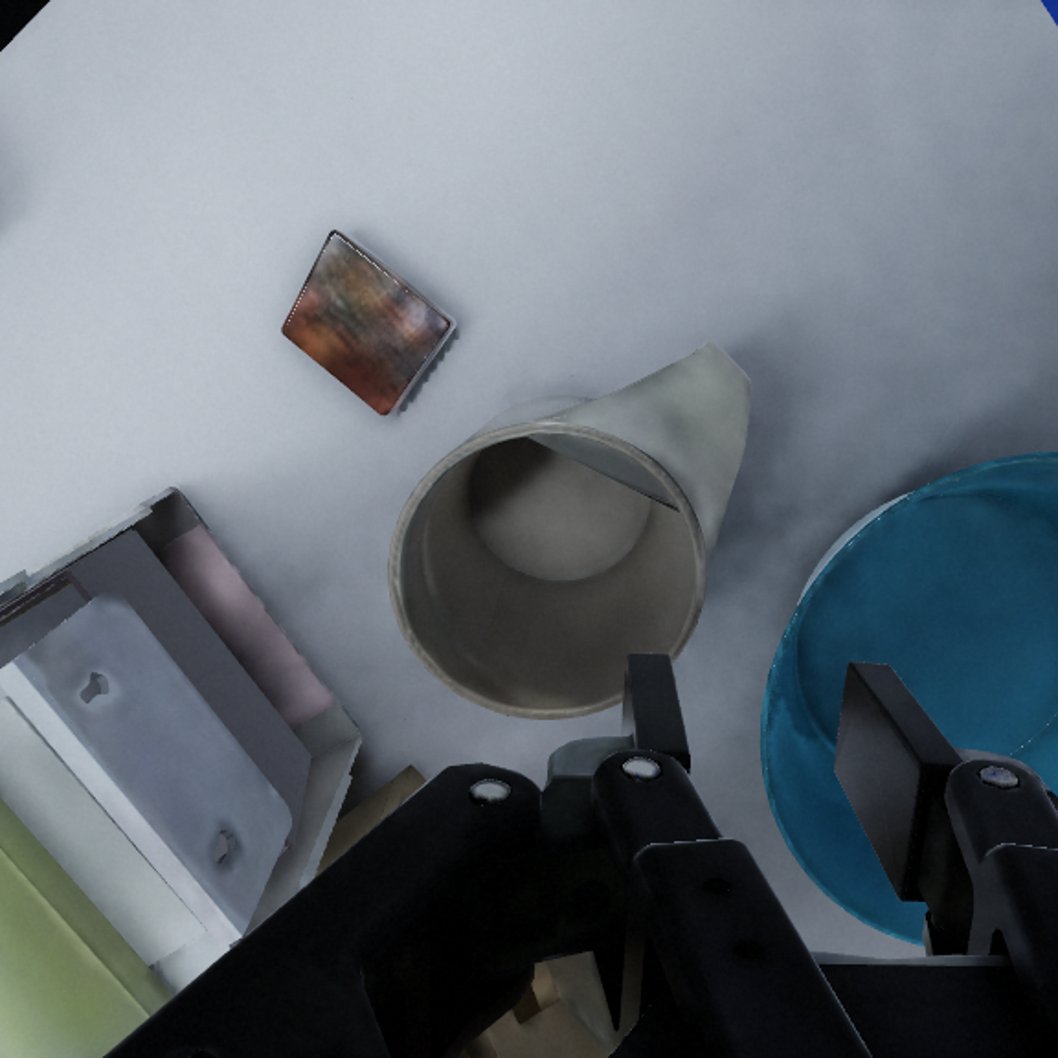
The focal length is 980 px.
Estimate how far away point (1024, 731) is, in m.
0.392
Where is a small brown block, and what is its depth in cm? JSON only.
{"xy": [388, 329], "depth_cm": 32.2}
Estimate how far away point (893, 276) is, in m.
0.344
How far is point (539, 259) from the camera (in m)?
0.334
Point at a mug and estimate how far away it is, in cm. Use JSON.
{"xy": [616, 557], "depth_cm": 35.9}
